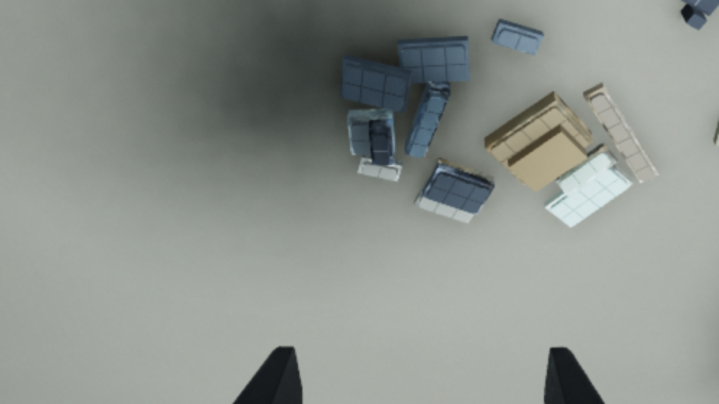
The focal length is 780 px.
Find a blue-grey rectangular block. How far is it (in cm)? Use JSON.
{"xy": [430, 64], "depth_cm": 26.4}
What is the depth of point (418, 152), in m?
0.284
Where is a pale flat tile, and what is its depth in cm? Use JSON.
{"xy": [608, 178], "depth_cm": 29.8}
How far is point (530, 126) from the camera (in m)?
0.277
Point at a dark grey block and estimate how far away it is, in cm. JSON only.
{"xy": [472, 188], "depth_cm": 29.7}
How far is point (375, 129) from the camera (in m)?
0.273
